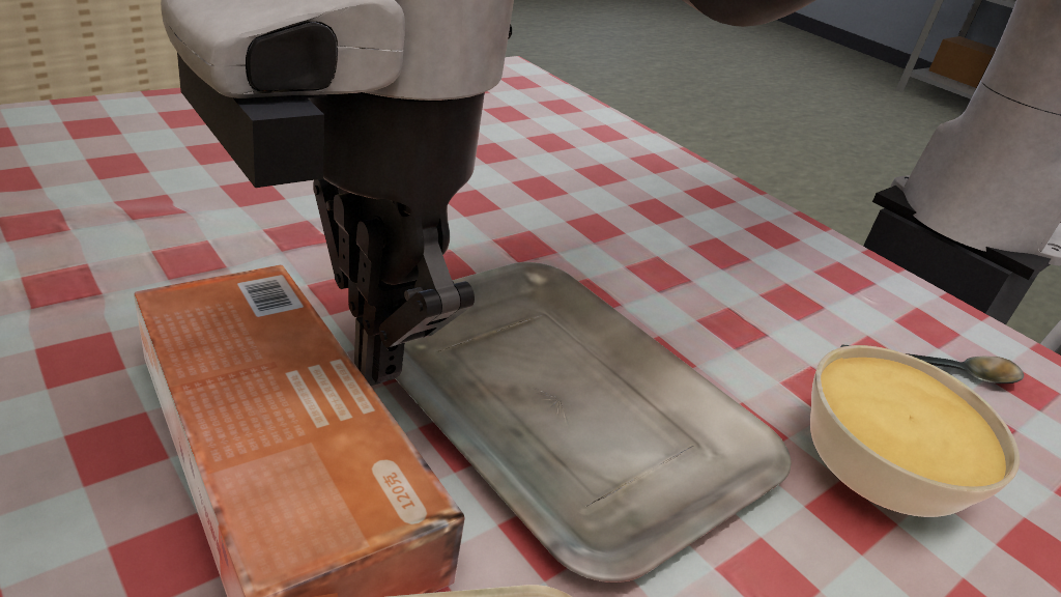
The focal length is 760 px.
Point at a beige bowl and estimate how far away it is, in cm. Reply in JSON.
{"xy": [892, 493], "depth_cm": 41.8}
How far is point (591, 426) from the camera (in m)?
0.47
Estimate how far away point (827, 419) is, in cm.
43.4
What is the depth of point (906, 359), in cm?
49.2
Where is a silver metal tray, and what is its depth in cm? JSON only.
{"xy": [547, 429], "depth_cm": 46.5}
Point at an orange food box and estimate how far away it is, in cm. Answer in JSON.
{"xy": [265, 436], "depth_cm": 36.2}
